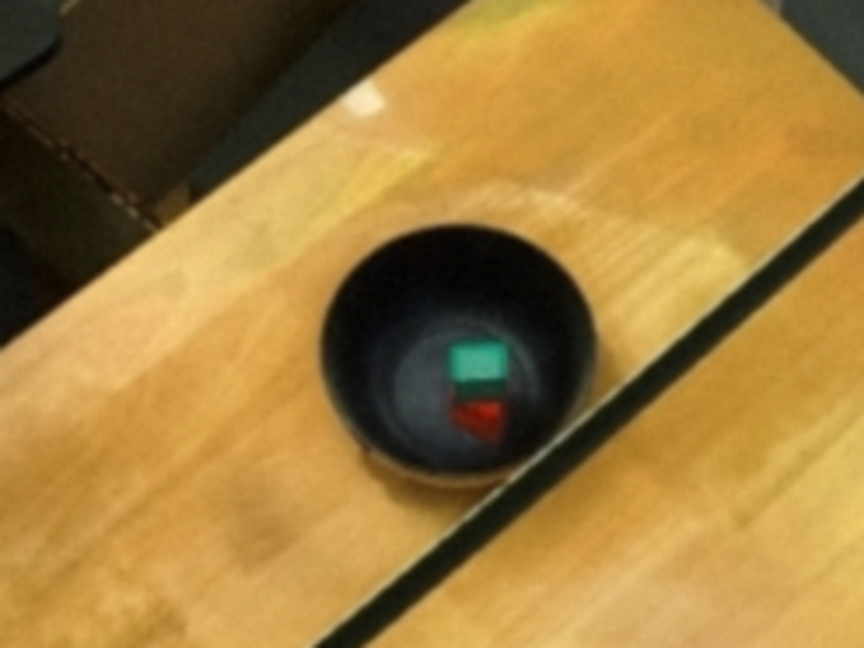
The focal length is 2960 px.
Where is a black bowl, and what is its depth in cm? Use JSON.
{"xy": [414, 327], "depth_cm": 189.0}
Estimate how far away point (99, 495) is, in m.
1.832
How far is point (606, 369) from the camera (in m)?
1.886
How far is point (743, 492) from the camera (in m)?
1.848
